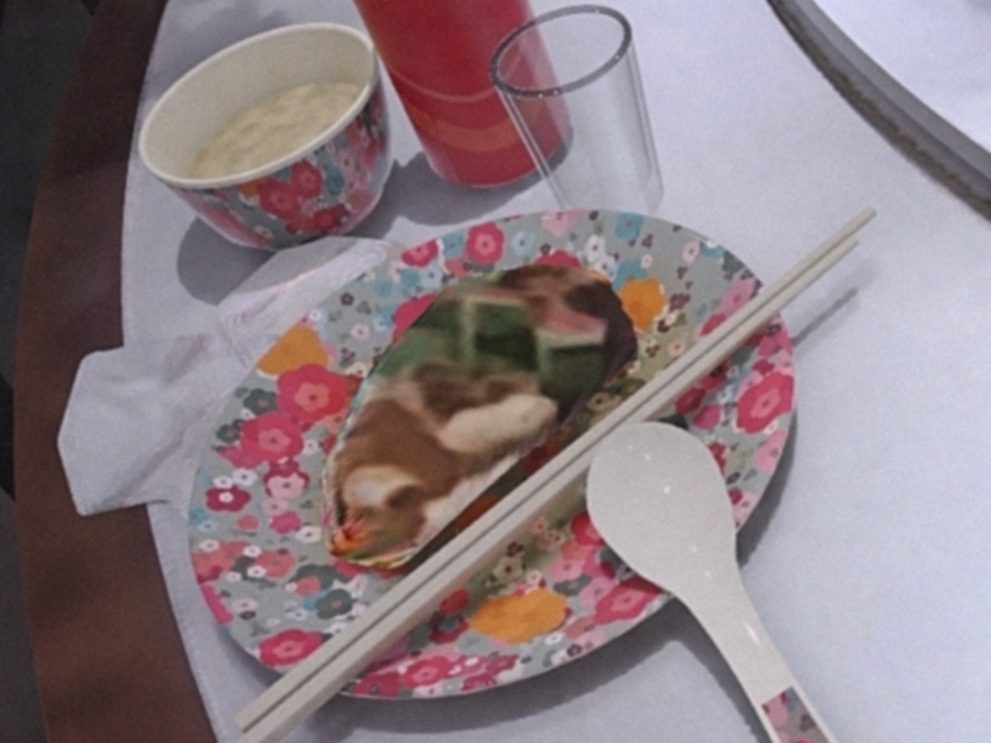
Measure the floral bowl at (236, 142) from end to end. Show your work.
Physical size ~ 9.9 cm
Opposite edges: (150, 172), (389, 112)
Size in pixels = sqrt((389 - 150)**2 + (172 - 112)**2) = 246 px
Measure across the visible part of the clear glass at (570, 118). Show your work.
Physical size ~ 4.9 cm
Opposite edges: (518, 129), (646, 103)
Size in pixels = sqrt((646 - 518)**2 + (129 - 103)**2) = 131 px
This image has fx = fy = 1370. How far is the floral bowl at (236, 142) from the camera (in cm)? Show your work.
Depth = focal length * physical size / size in pixels = 1370 * 9.9 / 246 = 55.1 cm
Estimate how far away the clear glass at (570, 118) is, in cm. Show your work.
Depth = focal length * physical size / size in pixels = 1370 * 4.9 / 131 = 51.2 cm
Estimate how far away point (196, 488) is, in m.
0.48
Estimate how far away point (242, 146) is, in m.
0.59
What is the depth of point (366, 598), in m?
0.45
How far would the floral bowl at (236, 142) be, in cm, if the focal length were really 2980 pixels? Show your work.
Depth = focal length * physical size / size in pixels = 2980 * 9.9 / 246 = 119.9 cm
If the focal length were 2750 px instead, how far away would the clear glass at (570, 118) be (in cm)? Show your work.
Depth = focal length * physical size / size in pixels = 2750 * 4.9 / 131 = 102.9 cm
